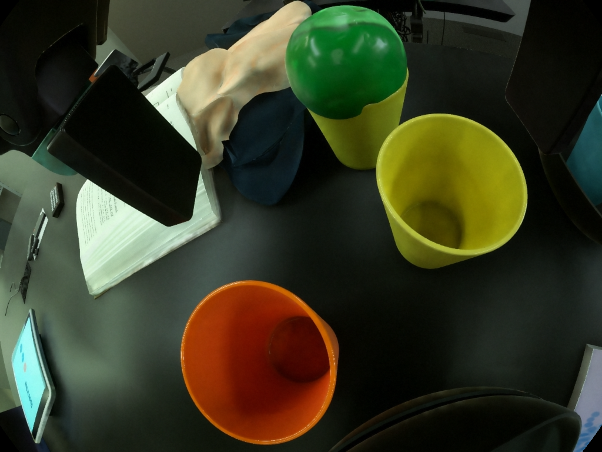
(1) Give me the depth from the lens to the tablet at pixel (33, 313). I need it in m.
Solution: Somewhere near 0.298 m.
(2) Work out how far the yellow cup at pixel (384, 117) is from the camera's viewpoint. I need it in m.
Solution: It's 0.140 m away.
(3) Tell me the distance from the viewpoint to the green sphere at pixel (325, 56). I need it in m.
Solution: Close to 0.105 m.
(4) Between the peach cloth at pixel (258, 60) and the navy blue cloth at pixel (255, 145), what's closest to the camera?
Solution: The peach cloth sits closer.
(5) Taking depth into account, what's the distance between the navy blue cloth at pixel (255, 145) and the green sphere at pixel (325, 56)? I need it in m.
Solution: approx 0.140 m
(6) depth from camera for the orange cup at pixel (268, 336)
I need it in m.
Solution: The depth is 0.171 m.
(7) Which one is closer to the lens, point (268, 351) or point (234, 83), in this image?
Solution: Point (268, 351), by the look of it.
